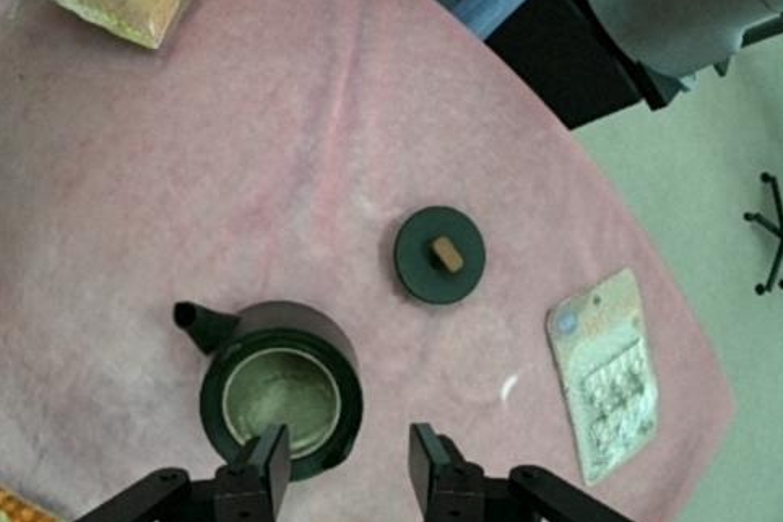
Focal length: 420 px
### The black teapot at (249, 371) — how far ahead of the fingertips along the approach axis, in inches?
That'd be 4 inches.

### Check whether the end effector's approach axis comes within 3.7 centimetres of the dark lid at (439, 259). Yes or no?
no

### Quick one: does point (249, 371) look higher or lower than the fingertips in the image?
Point (249, 371) is higher in the image.

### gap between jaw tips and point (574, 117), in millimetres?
It's 418 millimetres.

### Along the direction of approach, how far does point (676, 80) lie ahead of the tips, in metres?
0.14 metres.

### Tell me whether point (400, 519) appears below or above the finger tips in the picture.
Point (400, 519) appears below the finger tips in the picture.

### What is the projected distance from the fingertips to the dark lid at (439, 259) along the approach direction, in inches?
The dark lid at (439, 259): 4 inches.

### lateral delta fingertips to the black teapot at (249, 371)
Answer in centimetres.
6 centimetres left, roughly.

